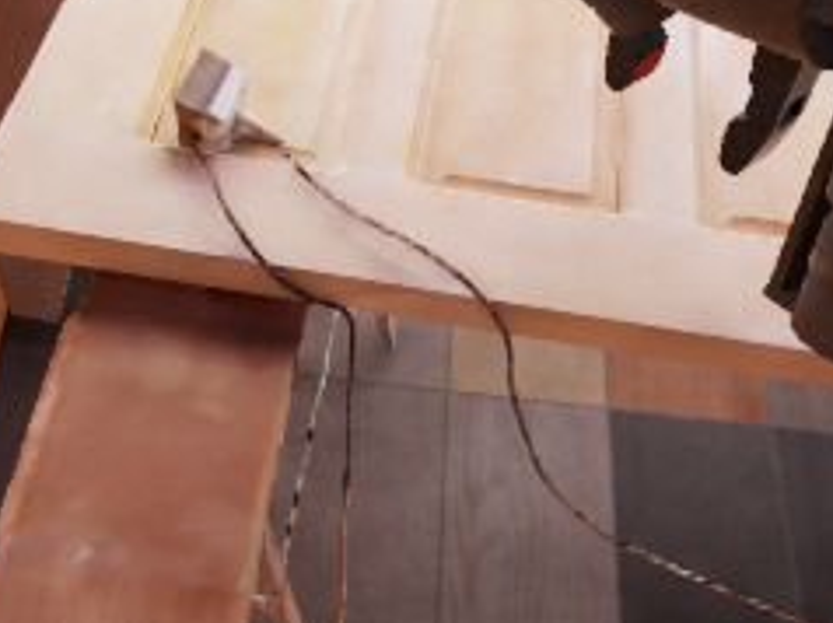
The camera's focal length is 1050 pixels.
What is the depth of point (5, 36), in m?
1.70
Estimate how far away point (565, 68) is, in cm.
110.4
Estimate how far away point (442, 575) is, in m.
1.79
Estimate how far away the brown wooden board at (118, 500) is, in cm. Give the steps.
Physical span ≈ 21.3 cm
Edges: (10, 477), (265, 533)
Span in the image = sqrt((265 - 10)^2 + (533 - 477)^2) = 261 px
Distance from the camera = focal length * physical span / span in the image = 1050 * 21.3 / 261 = 85.7 cm
